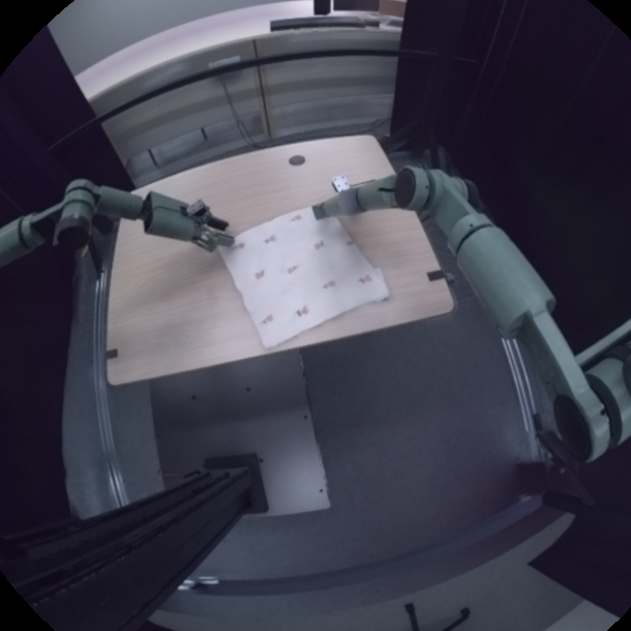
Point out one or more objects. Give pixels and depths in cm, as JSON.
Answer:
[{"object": "black swivel chair", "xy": [410, 608], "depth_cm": 75.3}, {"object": "white cloth", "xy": [298, 264], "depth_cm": 59.5}]

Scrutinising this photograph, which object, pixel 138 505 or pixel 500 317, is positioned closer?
pixel 500 317

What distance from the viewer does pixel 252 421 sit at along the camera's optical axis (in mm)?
791

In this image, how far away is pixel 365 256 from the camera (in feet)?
1.968

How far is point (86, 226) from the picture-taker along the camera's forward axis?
0.306m

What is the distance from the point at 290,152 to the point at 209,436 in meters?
0.873

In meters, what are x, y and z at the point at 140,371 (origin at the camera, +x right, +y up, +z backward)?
(-0.386, -0.120, -0.534)

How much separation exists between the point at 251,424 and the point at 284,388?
0.150m

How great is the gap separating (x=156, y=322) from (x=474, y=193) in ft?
2.104

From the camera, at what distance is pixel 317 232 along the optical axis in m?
0.622

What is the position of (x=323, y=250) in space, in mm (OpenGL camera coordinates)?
(16, 140, -604)

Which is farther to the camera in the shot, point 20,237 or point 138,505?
point 138,505

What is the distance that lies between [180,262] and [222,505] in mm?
543

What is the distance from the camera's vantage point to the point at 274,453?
75.8 centimetres

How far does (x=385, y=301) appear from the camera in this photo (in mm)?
563

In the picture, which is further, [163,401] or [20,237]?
[163,401]

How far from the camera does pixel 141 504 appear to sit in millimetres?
367

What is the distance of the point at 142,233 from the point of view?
0.659 metres
